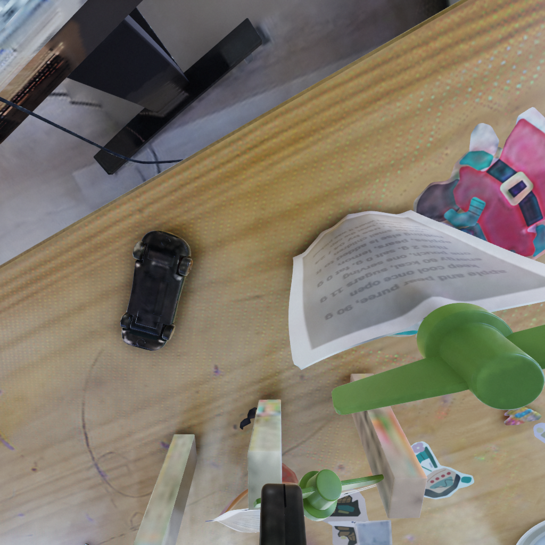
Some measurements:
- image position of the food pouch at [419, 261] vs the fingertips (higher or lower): higher
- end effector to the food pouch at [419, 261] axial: 3.6 cm
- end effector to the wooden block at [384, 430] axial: 5.9 cm
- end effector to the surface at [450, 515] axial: 10.5 cm
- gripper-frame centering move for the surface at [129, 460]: 10.8 cm to the left; 11.0 cm down
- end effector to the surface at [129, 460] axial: 10.9 cm
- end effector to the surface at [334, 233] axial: 8.9 cm
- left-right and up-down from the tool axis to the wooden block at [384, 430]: 5.5 cm to the right; 3.1 cm down
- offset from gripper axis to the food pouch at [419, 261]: 4.8 cm to the right; 6.8 cm up
